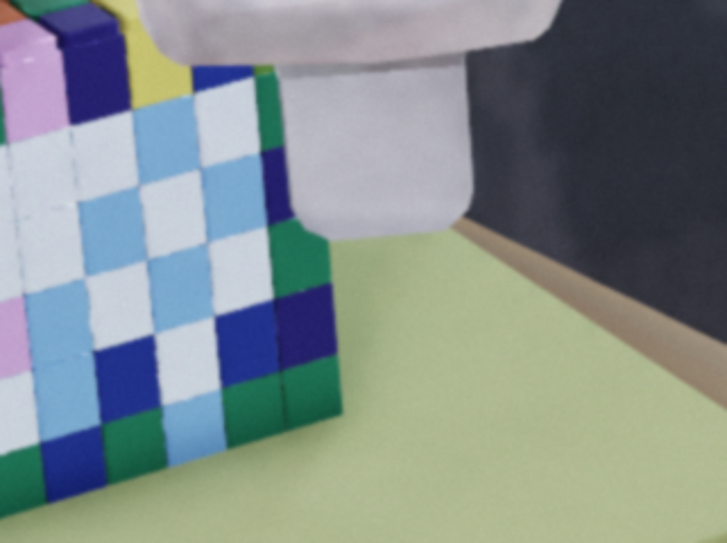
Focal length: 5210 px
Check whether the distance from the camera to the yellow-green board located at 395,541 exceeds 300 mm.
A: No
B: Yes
B: Yes
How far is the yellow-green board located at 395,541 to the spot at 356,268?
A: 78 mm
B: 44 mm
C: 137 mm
A: 78 mm
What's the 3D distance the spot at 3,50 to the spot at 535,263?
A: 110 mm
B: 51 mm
A: 110 mm
